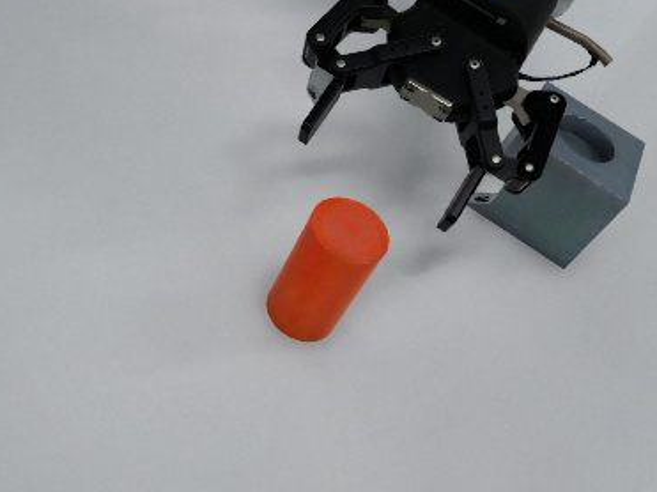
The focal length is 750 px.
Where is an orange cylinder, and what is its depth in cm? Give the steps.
Location: (312, 303)
Opposite edges: (282, 332), (366, 206)
Size in pixels = √((366 − 282)² + (332 − 206)²) = 151 px
Actual size ≈ 9.1 cm
Distance = focal length × actual size ÷ size in pixels = 750 × 9.1 ÷ 151 = 45.2 cm
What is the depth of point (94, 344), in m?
0.39
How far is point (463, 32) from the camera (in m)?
0.44
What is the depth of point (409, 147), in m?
0.60
